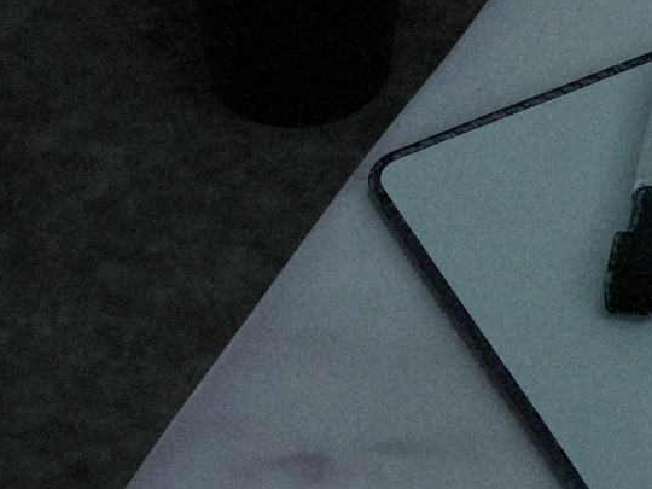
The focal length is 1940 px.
[INFO] point x=499, y=159 depth estimate: 64.6 cm
[INFO] point x=448, y=98 depth value: 67.4 cm
[INFO] measured depth of point x=607, y=417: 57.5 cm
[INFO] camera-to-point x=347, y=333 distance: 60.6 cm
[INFO] lens-to-point x=469, y=202 distance: 63.4 cm
[INFO] depth of point x=450, y=341: 60.2 cm
[INFO] point x=533, y=116 distance from viewpoint: 65.9 cm
